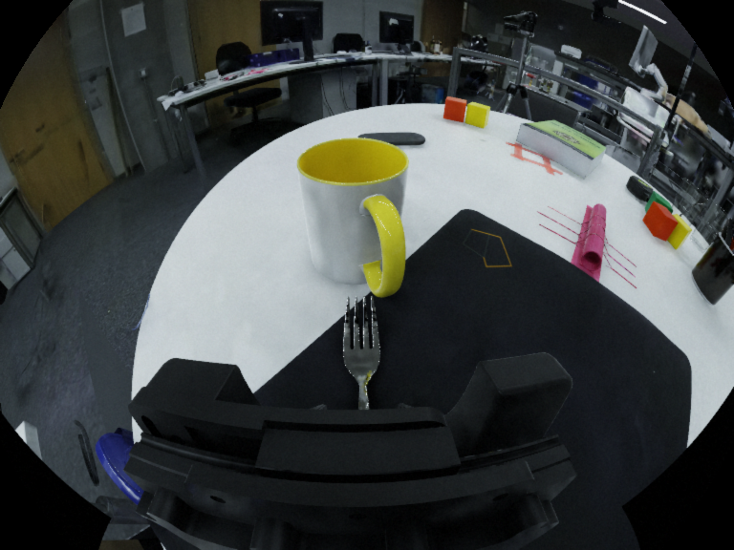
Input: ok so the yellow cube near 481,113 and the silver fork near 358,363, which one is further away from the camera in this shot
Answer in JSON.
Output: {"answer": "yellow cube"}
